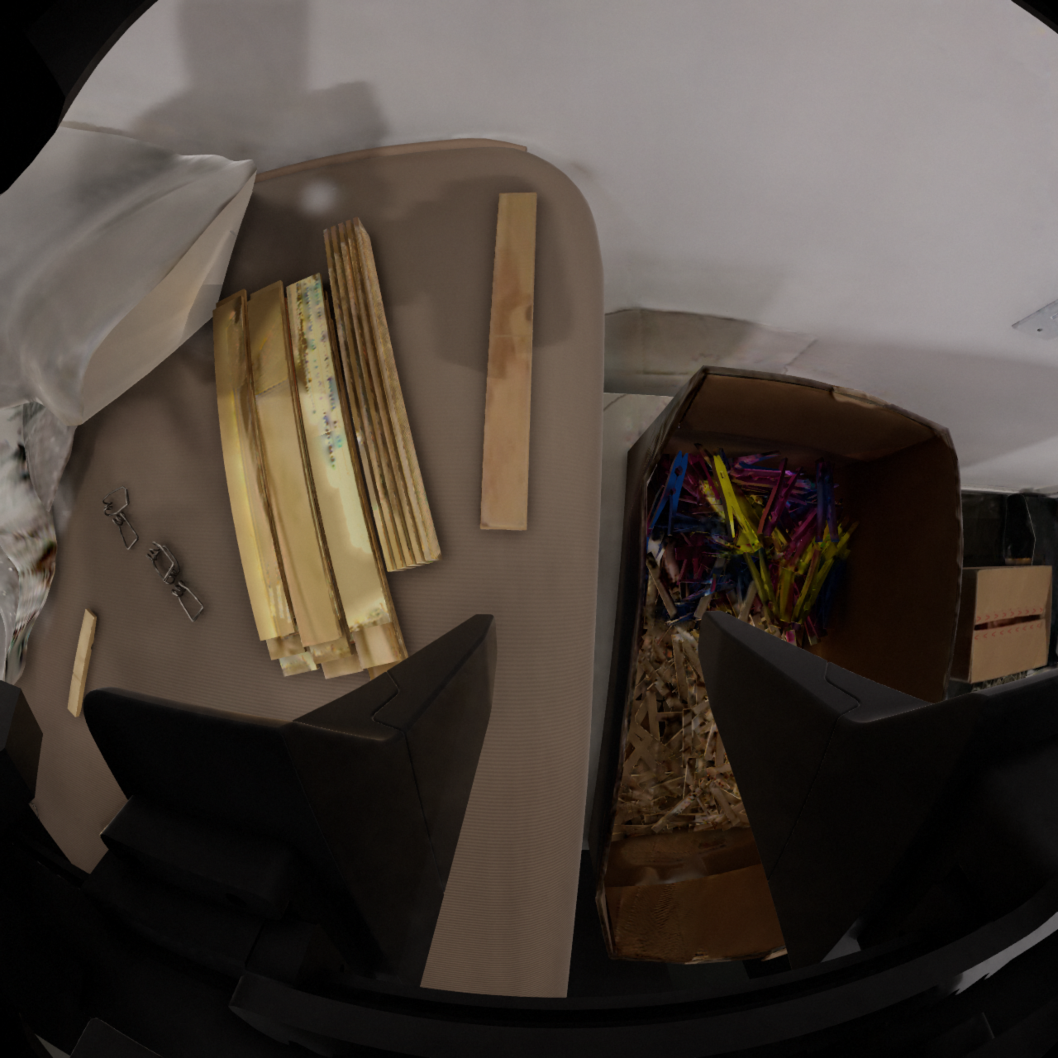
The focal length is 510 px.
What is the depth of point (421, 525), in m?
0.191
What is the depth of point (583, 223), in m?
0.232
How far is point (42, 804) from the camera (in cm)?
21.5
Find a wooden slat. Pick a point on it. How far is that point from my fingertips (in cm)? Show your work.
Where the fingertips would meet: pixel (599, 637), depth ≈ 10.7 cm
Wooden slat: pixel (512, 414), depth ≈ 20.9 cm
Ahead = object depth - fingertip depth = 20.9 - 10.7 = 10.2 cm
Right of the fingertips ≈ -2.2 cm
Down from the fingertips ≈ -7.1 cm
Total distance = √(ahead² + right² + down²) = √(10.2² + (-2.2)² + (-7.1)²) = 12.6 cm
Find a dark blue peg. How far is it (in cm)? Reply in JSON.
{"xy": [826, 493], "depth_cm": 47.3}
